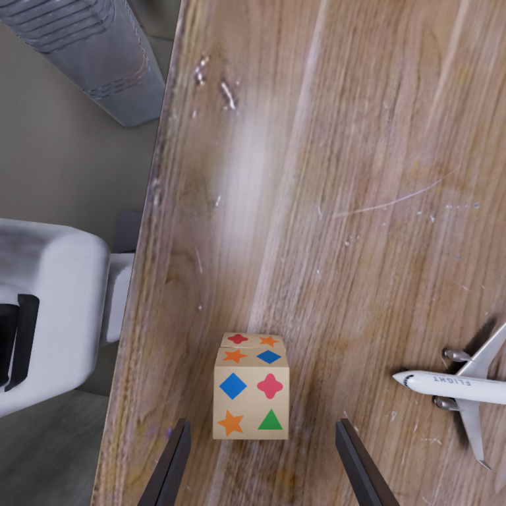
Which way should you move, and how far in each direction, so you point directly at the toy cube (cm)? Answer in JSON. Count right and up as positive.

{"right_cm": -0.1, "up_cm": 2.2}

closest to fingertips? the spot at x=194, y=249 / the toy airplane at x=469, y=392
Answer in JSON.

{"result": "spot at x=194, y=249"}

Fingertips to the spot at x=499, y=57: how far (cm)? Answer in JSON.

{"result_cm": 32.3}

